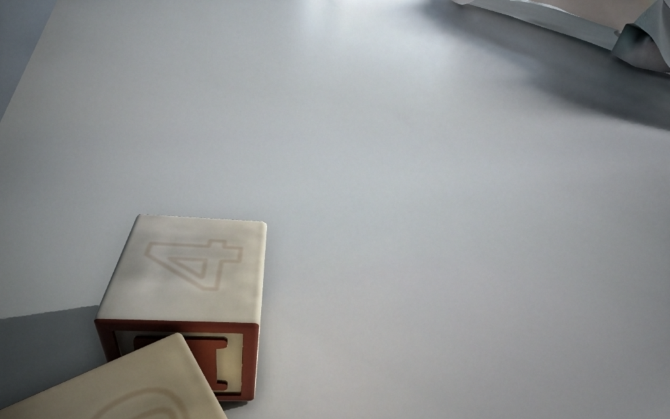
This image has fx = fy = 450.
I'm wondering how far pixel column 480, row 139 is from pixel column 102, row 121. Use cm. No need to be exact.
17 centimeters.
I'm wondering how far pixel column 256, row 293 is from pixel column 337, row 168. Use cm. No need to be exact.
10 centimeters.
I'm wondering how far pixel column 565, row 413 is from pixel column 96, row 182. Use cm. No need to be exact.
16 centimeters.
Between pixel column 96, row 182 and pixel column 102, row 121, which is at greater depth?
Pixel column 102, row 121.
Depth of pixel column 480, row 139 from the viewer in cm? No need to be exact.
23 centimeters.
Give me the depth of pixel column 602, row 19. Use cm. No need to be exact.
47 centimeters.
